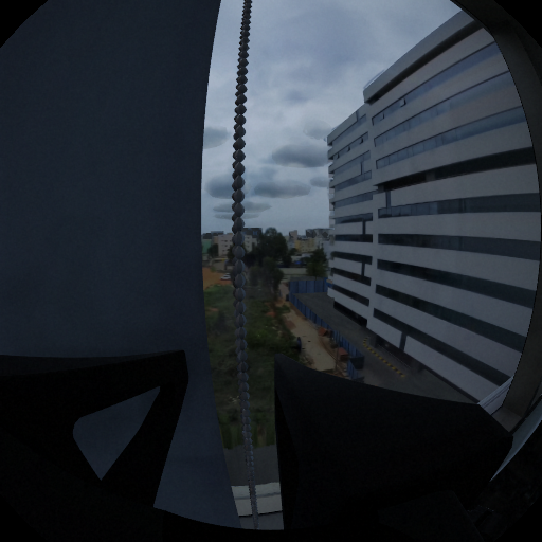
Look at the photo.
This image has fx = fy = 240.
1. Find the real distance, not the image one, between the bead chain seen at <241, 322> and the spot at pixel <70, 229>.
A) 20.6cm B) 38.4cm C) 11.0cm
C) 11.0cm
2. farther from camera: the spot at pixel <195, 454> or the bead chain seen at <241, 322>?
A) the spot at pixel <195, 454> B) the bead chain seen at <241, 322>
A) the spot at pixel <195, 454>
3. The spot at pixel <70, 229> is how far from the camera?
A) 21.3cm B) 10.2cm
B) 10.2cm
4. I need to know: is the spot at pixel <197, 325> over 20cm from the camera?
A) No B) Yes
A) No
